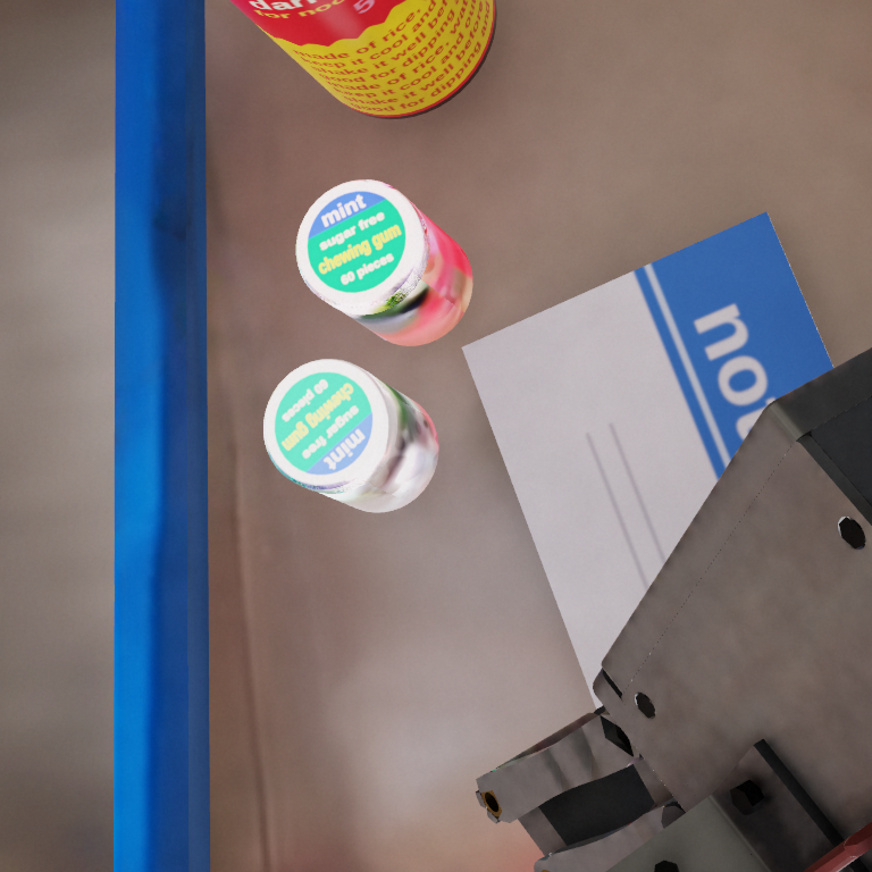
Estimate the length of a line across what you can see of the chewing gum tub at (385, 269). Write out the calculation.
Real size ≈ 5.0 cm
Edge pixels: (350, 316), (420, 211)
Size in the image = √((420 − 350)² + (316 − 211)²) = 126 px
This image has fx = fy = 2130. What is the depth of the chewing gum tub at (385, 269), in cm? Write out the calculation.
Depth = focal length × real size / size in the image = 2130 × 5.0 / 126 = 84.5 cm
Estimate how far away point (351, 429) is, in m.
0.821
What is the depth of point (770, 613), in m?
0.288
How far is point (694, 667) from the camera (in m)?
0.309
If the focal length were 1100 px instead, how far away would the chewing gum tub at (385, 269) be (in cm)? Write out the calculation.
Depth = focal length × real size / size in the image = 1100 × 5.0 / 126 = 43.7 cm
